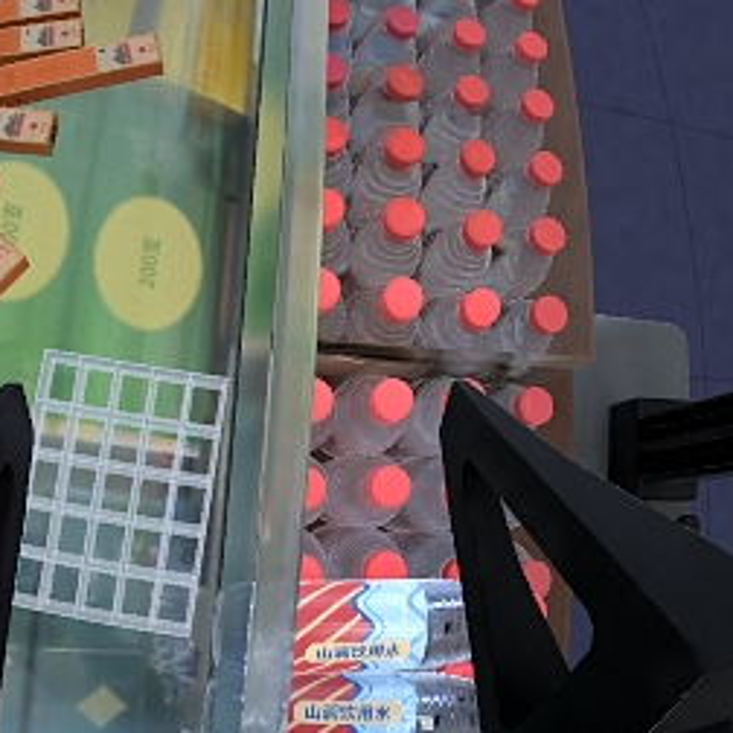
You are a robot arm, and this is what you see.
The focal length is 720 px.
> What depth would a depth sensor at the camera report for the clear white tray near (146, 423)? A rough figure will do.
about 26 centimeters
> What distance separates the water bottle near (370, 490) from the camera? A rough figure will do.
about 51 centimeters
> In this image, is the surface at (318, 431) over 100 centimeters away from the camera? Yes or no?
no
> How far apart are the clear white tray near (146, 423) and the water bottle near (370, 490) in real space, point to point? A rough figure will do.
about 28 centimeters
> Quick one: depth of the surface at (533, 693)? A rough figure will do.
about 11 centimeters
